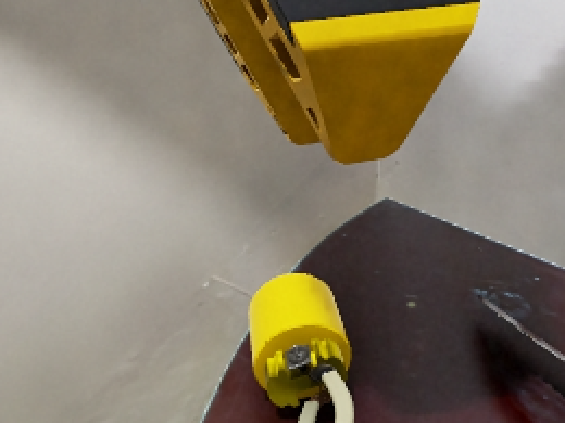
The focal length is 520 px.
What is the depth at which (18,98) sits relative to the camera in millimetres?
441

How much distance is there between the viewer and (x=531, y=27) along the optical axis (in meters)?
0.433

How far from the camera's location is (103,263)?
540 mm

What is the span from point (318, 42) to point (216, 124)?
1.505ft

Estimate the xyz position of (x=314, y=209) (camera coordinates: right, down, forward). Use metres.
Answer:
(0.043, -0.007, 0.645)

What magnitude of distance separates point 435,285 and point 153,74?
356 millimetres

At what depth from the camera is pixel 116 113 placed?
0.483 meters

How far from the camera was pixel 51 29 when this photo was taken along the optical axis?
430 mm

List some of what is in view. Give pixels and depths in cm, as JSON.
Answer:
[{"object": "yellow electrical connector", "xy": [307, 306], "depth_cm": 16.7}]

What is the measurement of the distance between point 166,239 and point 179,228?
17 millimetres

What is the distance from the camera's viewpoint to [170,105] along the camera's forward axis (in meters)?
0.503

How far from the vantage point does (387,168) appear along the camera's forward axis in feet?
2.157

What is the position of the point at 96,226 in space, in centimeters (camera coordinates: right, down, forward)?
(-17.7, 1.1, 52.0)

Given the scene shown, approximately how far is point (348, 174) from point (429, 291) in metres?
0.436

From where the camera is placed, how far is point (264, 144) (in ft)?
1.874
